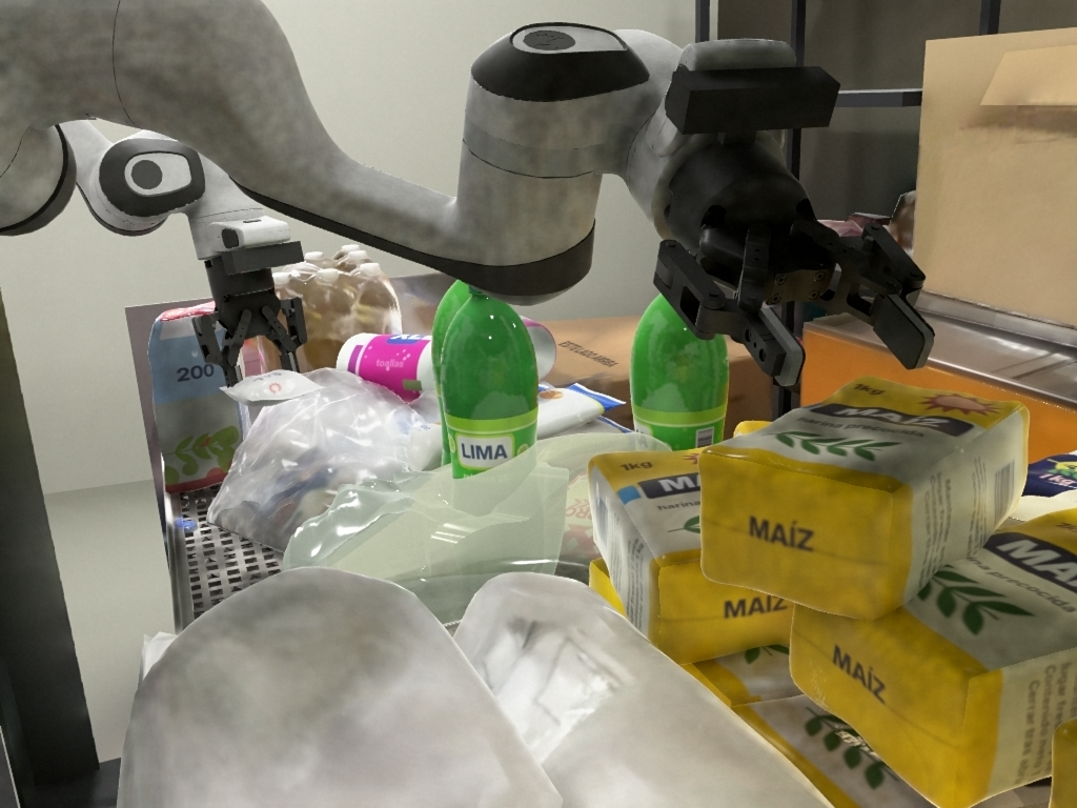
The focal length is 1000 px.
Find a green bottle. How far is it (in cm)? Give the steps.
Location: (476, 420)
Opposite edges: (440, 384), (538, 384)
Size in pixels = 538 − 440 = 98 px
Real size ≈ 9.9 cm
Distance from the camera = focal length × real size / size in pixels = 1000 × 9.9 / 98 = 101.0 cm
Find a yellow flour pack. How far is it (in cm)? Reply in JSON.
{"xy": [842, 534], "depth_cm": 40.6}
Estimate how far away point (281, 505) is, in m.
1.230
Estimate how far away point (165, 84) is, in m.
0.617
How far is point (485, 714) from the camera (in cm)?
43.4
